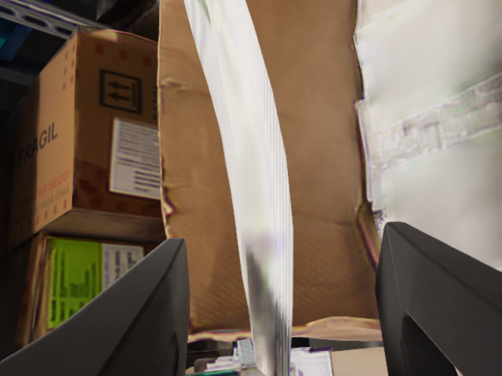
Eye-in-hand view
Prompt: Along the approach direction, how far must the gripper still advance to reach the white strip located at (x=248, y=159)? [centimeters]
Response: 1.0 cm.

Prompt: What's the distance from the claw tips to point (x=244, y=75)? [centimeters]
Response: 3.1 cm.

Prompt: In the gripper's own coordinates, how far up or down is the white strip located at (x=248, y=159) from its approach axis? [centimeters]
Response: 1.3 cm up.

Prompt: What is the depth value of point (x=239, y=112)? [centimeters]
Response: 8.9 cm.

Prompt: How far is point (x=239, y=112) displaced vertically from the end effector's aim, in the end effector frame? [centimeters]
Response: 1.9 cm up.

Prompt: How far am I from point (x=464, y=225), measured at the fingertips? [centimeters]
Response: 42.0 cm.

